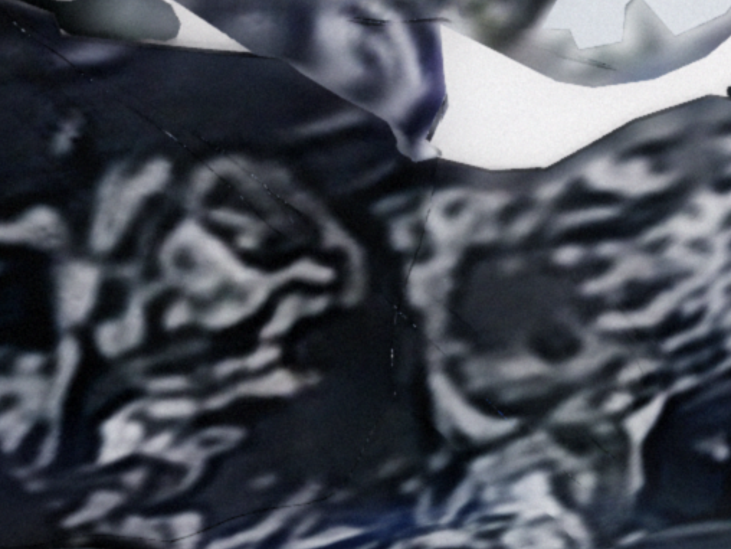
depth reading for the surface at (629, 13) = 106mm
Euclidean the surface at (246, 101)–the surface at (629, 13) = 42mm
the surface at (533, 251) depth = 124mm
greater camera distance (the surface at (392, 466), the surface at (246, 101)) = the surface at (392, 466)
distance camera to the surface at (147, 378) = 119mm
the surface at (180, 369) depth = 119mm
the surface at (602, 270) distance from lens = 125mm
